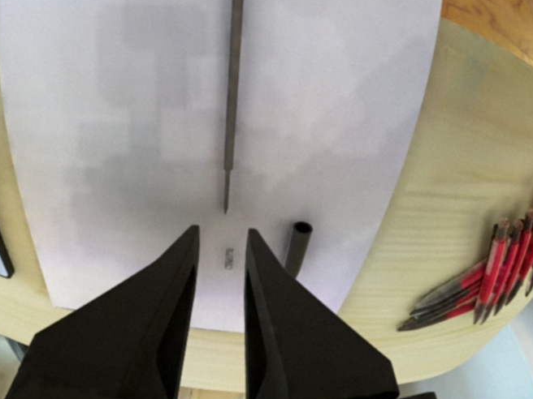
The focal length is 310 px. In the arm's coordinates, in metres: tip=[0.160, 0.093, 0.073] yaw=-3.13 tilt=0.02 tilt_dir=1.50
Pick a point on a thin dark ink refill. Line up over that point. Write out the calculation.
Thin dark ink refill: at (239, 8)
Spot straight below the gripper: (227, 188)
Gap right in the image ≈ 0.001 m
Gap up in the image ≈ 0.080 m
Image right, in the arm's axes = (cos(yaw), sin(yaw)) = (cos(-3.13), sin(-3.13)) = (-1.000, -0.012)
Image up, in the arm's axes = (-sin(yaw), cos(yaw)) = (0.012, -1.000)
Move = gap right × image right + gap up × image up = 0.001 × (-1.000, -0.012) + 0.080 × (0.012, -1.000) = (0.000, -0.080) m
New position = tip + move = (0.160, 0.093) + (0.000, -0.080) = (0.160, 0.013) m
Length of the move = √(0.000² + (-0.080)²) = 0.080 m
Lined up before moving (within 0.02 m)? 0.080 ≥ 0.02, so no
